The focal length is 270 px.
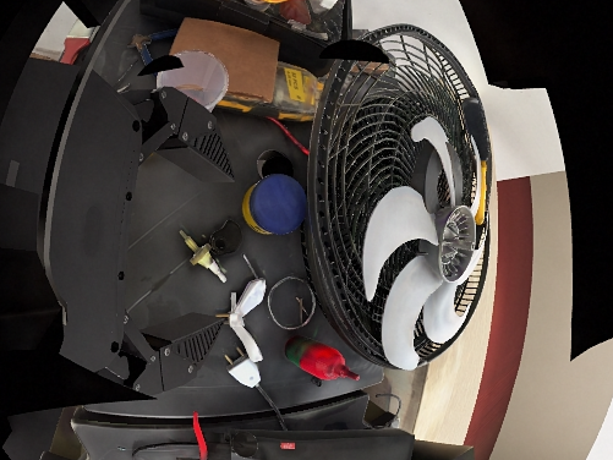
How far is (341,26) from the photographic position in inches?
13.57

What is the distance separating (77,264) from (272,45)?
1.201 feet

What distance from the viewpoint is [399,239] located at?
0.29 meters

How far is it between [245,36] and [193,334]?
352mm

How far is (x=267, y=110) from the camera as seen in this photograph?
32.5 cm

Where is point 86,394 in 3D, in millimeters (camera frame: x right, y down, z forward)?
(-13, 10, 10)

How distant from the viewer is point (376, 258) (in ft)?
0.92

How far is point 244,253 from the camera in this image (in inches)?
12.59

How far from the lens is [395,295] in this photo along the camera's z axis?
0.33 meters

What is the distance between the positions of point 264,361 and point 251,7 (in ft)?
1.50

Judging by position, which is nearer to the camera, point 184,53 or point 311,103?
point 184,53

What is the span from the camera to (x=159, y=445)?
0.24 metres

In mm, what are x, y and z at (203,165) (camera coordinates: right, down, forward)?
(-64, -39, 155)

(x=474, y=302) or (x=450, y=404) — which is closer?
(x=474, y=302)

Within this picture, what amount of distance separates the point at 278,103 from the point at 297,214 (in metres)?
0.15

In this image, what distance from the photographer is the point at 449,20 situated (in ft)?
1.28

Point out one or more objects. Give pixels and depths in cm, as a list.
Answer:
- black fan grille [322,233]: 25.2 cm
- fan blades [437,269]: 35.7 cm
